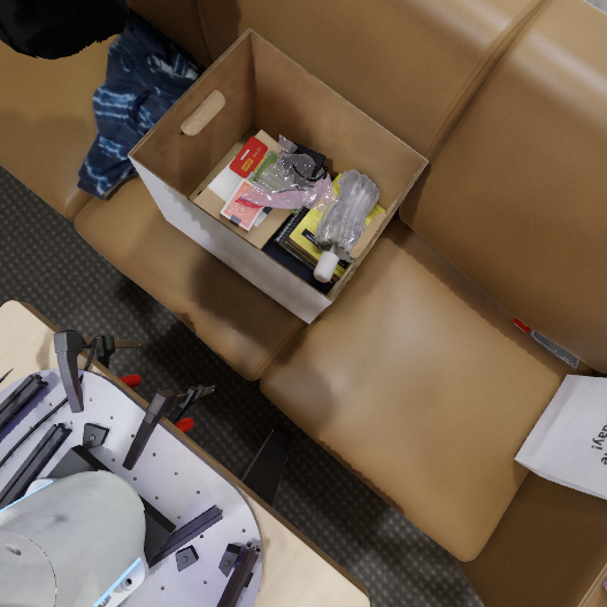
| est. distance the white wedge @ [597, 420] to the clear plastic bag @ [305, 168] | 29.3 inches |
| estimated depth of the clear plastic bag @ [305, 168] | 30.1 inches |
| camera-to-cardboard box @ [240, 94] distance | 30.2 inches |
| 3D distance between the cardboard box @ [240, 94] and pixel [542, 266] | 26.2 inches |
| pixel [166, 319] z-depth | 52.1 inches |
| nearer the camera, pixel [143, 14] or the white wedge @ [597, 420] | The white wedge @ [597, 420] |
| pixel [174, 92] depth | 36.9 inches |
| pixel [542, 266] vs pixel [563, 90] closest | Pixel [563, 90] |
